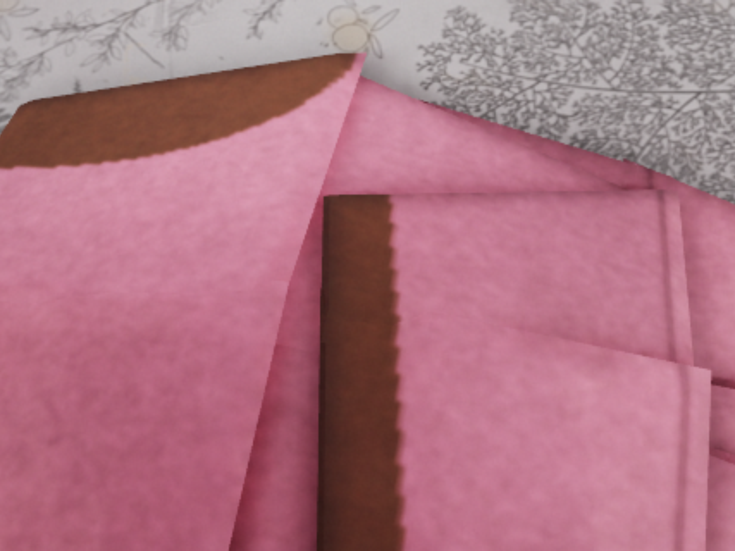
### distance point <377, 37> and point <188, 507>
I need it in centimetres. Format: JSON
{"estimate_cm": 13.4}

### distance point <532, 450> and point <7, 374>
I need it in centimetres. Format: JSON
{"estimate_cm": 10.5}

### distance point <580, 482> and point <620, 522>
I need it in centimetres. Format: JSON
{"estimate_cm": 0.9}

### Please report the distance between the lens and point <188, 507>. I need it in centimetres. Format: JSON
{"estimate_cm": 11.2}

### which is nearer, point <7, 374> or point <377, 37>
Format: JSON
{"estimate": "point <7, 374>"}

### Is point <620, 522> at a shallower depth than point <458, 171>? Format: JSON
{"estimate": true}

